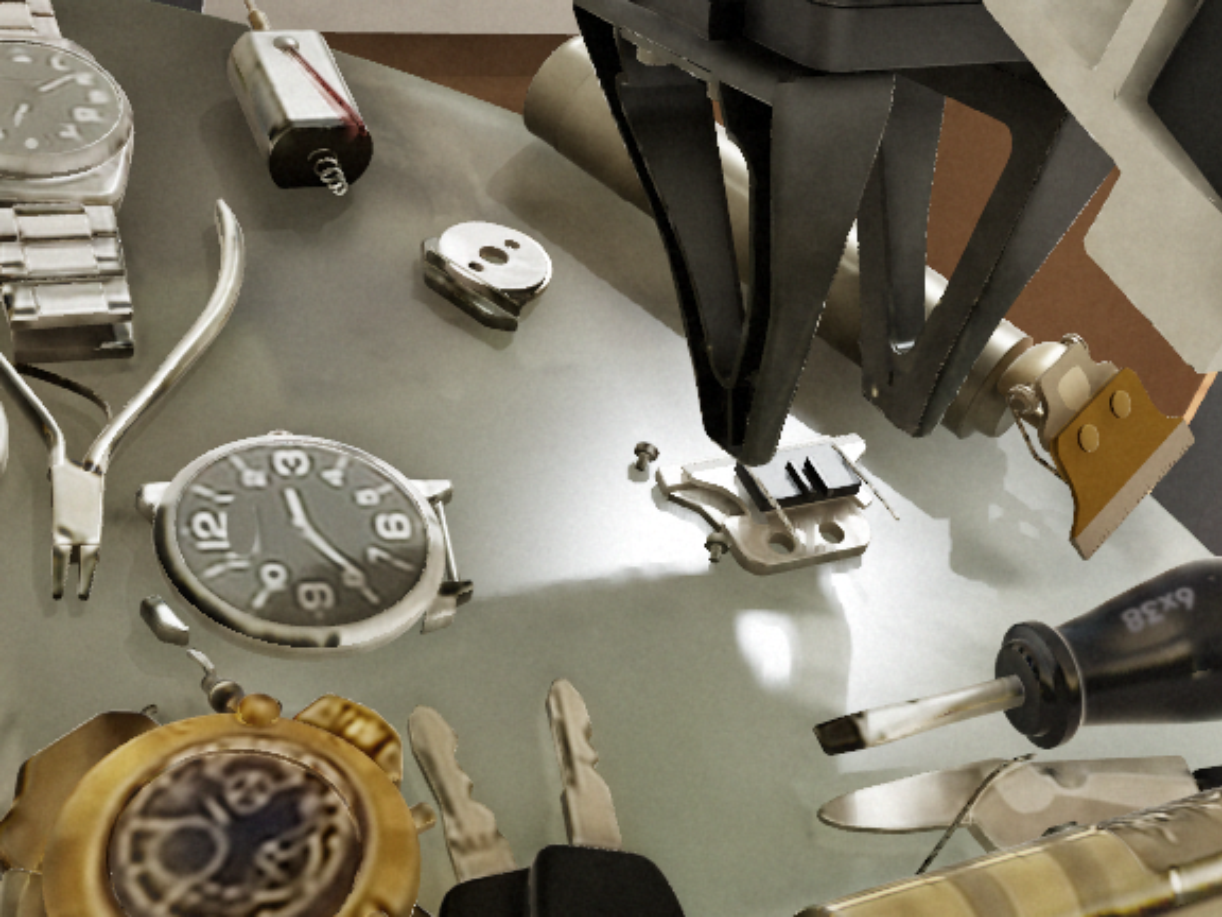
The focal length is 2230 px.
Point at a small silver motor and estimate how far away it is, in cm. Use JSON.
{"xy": [283, 83], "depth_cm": 41.7}
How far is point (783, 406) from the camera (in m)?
0.355
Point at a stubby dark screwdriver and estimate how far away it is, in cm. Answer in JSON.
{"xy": [1199, 648], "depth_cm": 36.8}
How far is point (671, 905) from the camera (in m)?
0.325
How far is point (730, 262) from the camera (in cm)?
36.3
